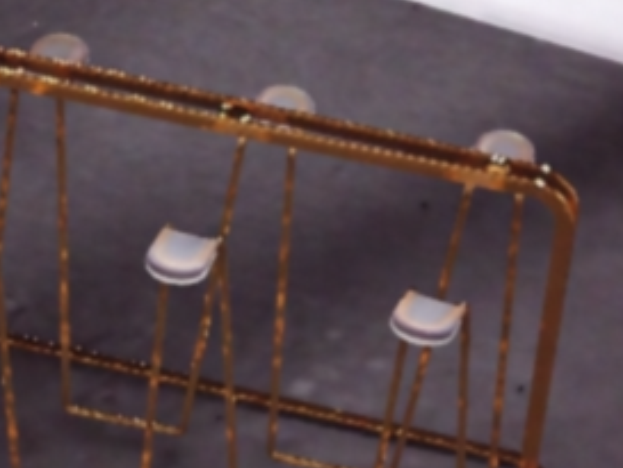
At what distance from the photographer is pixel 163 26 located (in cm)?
140.6

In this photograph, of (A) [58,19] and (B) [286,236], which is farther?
(A) [58,19]

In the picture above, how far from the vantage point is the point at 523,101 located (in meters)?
1.380

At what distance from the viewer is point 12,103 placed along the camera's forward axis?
3.638ft

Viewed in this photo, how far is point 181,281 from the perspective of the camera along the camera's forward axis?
1012 millimetres

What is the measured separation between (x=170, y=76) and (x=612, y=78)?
0.198m

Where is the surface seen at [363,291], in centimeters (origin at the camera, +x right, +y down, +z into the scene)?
(2.1, 2.3, 125.6)

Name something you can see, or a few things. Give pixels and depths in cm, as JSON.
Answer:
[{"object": "gold cup rack", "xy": [441, 318], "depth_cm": 100.6}]

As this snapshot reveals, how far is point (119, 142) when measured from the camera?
4.355 feet

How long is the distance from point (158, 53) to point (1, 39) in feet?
0.230

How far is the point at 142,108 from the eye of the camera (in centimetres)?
103.8

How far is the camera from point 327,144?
1.026 m

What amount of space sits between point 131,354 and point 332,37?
254mm

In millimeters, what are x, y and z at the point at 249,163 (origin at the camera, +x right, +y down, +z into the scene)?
(-26, -30, 1323)

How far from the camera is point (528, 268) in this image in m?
1.278

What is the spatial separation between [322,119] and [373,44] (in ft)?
1.231
